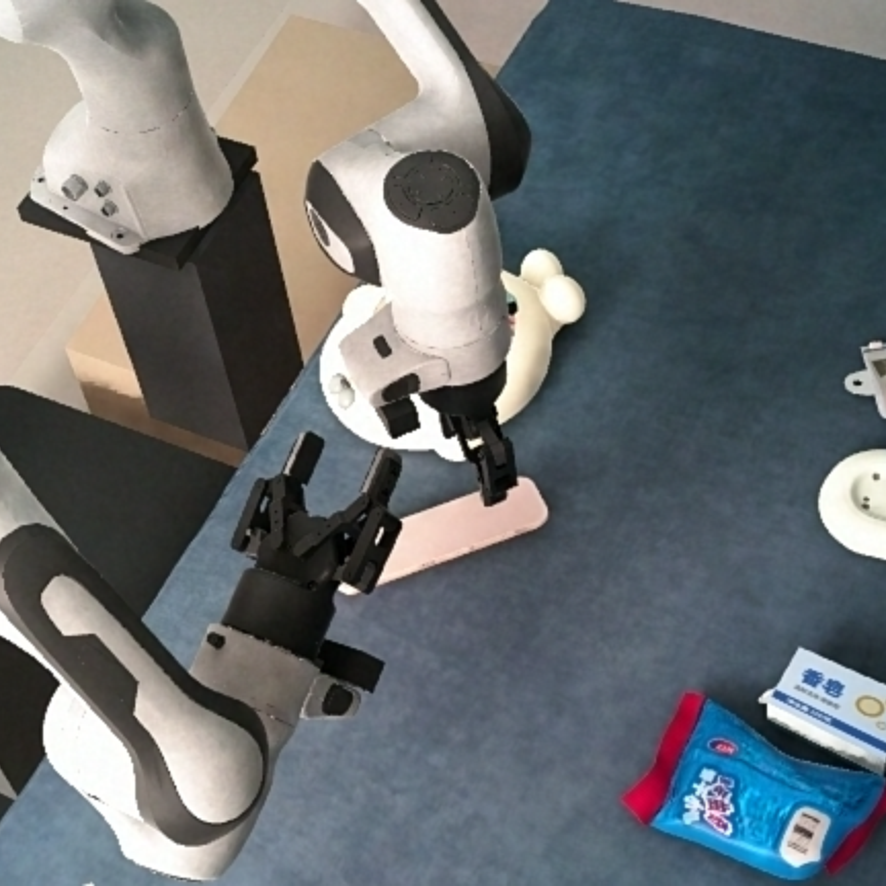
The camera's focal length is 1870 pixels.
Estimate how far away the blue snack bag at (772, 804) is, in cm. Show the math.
Physical size ≈ 17.0 cm
Edges: (658, 752), (861, 845)
Size in the image = √((861 - 658)² + (845 - 752)²) = 223 px
Depth = focal length · physical size / size in the image = 1870 · 17.0 / 223 = 142.6 cm
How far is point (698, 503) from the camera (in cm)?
167.8
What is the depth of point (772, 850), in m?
1.442
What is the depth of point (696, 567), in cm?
163.9
